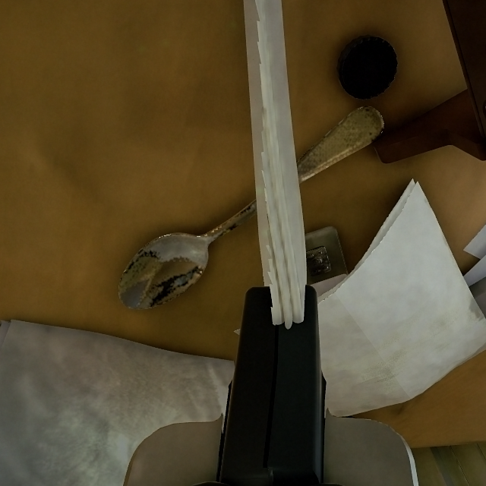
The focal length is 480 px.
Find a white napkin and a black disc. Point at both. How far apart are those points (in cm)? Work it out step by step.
White napkin: at (405, 269), depth ≈ 29.4 cm
Black disc: at (375, 55), depth ≈ 24.8 cm
Offset in the image plane ≈ 11.6 cm
Depth offset = 29.4 − 24.8 = 4.6 cm
Distance = √(offset in the image plane² + depth offset²) = √(11.6² + 4.6²) = 12.5 cm
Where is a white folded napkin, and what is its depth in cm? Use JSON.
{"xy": [282, 171], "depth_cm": 6.2}
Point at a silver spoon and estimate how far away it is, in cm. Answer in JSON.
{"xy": [148, 268], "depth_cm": 29.4}
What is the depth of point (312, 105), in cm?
26.1
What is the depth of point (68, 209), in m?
0.267
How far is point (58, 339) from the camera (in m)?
0.304
